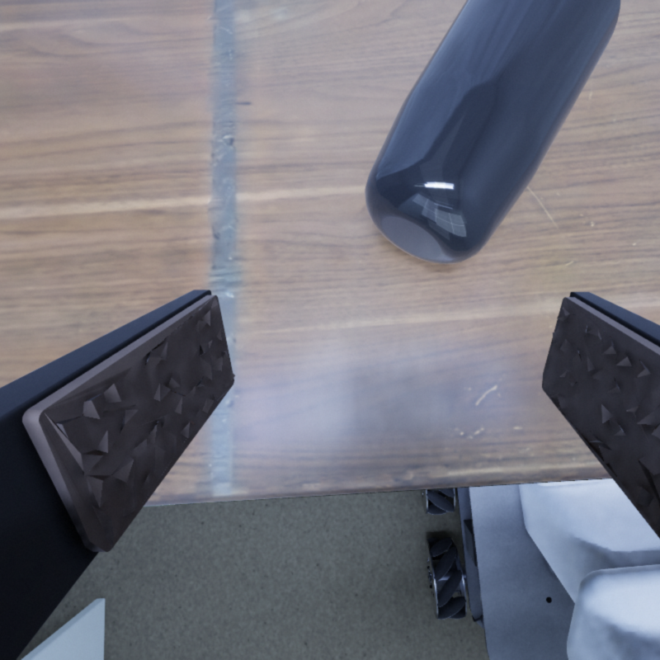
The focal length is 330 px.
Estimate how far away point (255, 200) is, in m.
0.262
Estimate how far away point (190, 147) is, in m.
0.269
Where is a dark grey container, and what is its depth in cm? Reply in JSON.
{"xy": [487, 139], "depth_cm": 16.6}
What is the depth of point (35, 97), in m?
0.279
